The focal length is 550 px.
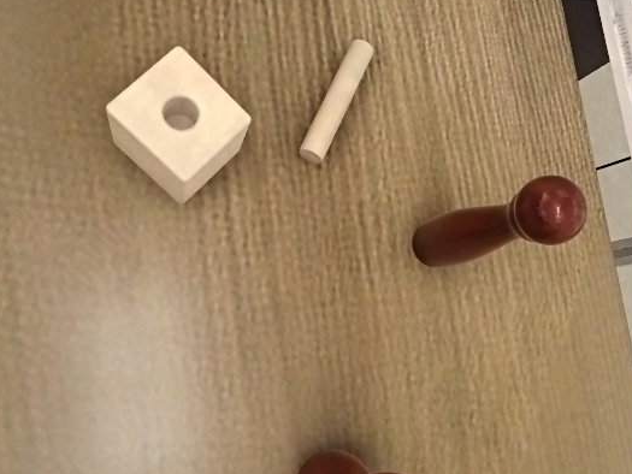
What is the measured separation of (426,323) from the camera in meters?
0.198

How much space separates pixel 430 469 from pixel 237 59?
6.24 inches

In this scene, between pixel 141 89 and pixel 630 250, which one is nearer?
pixel 141 89

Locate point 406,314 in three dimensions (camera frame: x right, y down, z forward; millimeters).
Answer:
(32, 28, 196)

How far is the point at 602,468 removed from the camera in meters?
0.207

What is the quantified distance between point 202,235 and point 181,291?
0.065 ft

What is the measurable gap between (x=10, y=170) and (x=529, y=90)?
0.195 meters

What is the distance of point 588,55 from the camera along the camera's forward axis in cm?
73.1

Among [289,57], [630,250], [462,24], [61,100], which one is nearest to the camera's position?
[61,100]

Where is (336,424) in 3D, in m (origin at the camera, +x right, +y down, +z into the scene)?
(0.007, 0.063, 0.183)

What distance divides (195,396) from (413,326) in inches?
3.11

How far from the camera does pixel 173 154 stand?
0.155 meters

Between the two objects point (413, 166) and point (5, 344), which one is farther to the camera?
point (413, 166)

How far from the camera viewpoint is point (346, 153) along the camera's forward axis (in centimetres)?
20.1

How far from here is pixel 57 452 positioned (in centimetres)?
15.9

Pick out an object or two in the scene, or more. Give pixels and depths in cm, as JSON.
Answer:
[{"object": "dark red wooden peg", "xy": [551, 197], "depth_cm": 13.6}, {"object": "light wooden block", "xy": [192, 148], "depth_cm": 15.7}, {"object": "wooden dowel", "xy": [358, 60], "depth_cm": 19.8}]

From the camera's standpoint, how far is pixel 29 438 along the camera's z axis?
6.22 inches

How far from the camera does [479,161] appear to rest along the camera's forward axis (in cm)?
21.6
